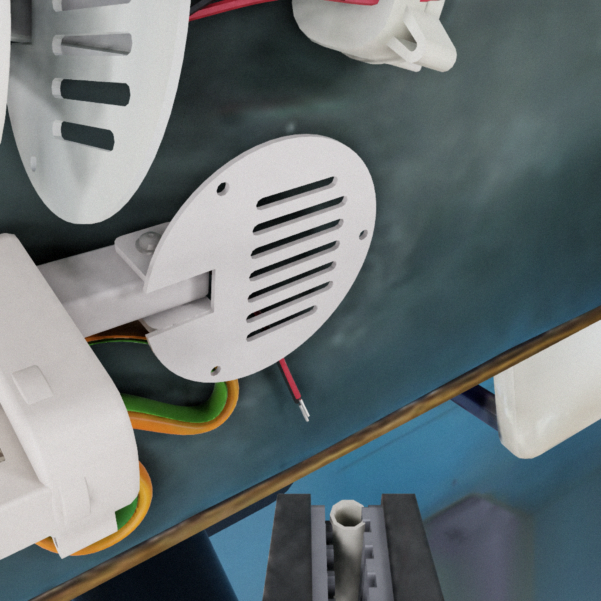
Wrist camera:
the white fixture at pixel (x=43, y=385) to the orange handled scissors at pixel (x=138, y=416) dist - 8.5 cm
depth reading for point (x=31, y=460) - 13.4 cm
the white fixture at pixel (x=43, y=385) camera distance - 13.8 cm
point (x=498, y=12) to point (x=263, y=574) straight line - 154.4 cm
the orange handled scissors at pixel (x=138, y=416) z-depth - 22.1 cm
point (x=188, y=216) depth (from camera) - 17.3 cm
point (x=53, y=573)–point (x=31, y=460) distance - 13.7 cm
which farther point (x=205, y=317) vs point (x=12, y=111) - point (x=205, y=317)
